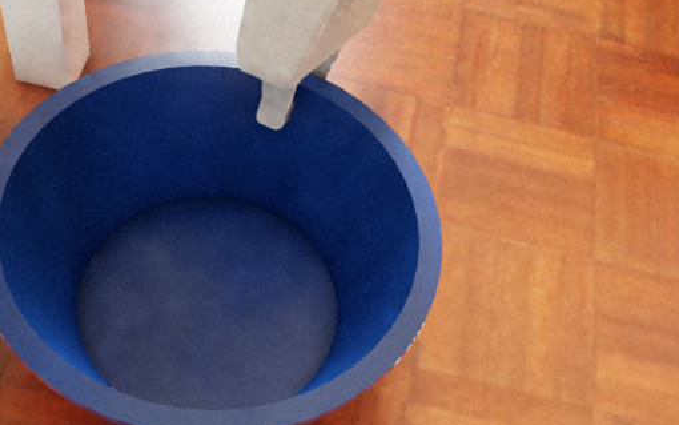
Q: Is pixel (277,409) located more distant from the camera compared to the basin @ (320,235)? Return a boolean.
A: False
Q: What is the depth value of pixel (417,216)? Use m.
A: Approx. 0.534 m.
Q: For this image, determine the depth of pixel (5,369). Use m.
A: Approx. 0.547 m.
